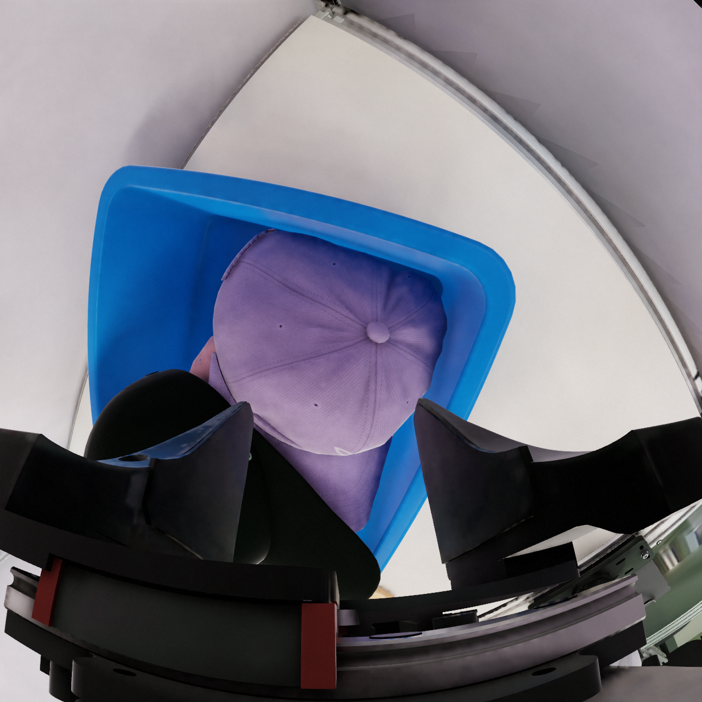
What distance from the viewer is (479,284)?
17.9cm

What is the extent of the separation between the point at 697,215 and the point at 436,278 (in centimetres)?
23.6

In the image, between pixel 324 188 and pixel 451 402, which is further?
pixel 324 188

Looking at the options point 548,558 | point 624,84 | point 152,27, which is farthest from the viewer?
point 152,27

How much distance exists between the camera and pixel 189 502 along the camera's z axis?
7.8 centimetres

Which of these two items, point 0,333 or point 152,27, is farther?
point 0,333

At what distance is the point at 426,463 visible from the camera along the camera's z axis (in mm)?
130

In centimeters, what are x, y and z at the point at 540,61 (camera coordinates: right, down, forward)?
(14.6, -22.3, 17.3)

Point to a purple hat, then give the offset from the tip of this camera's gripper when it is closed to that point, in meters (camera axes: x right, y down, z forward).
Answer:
[339,386], offset (0.001, -0.002, 0.036)

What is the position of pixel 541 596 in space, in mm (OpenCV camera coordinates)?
(288, 371, 378)

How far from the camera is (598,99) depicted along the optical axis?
16.0 cm

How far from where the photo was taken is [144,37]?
169 millimetres

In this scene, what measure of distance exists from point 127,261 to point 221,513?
246mm

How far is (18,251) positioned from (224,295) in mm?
245

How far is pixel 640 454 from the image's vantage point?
3.3 centimetres

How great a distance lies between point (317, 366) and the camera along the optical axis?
0.182 meters

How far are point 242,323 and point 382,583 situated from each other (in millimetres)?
426

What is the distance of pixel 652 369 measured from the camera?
27.1 centimetres
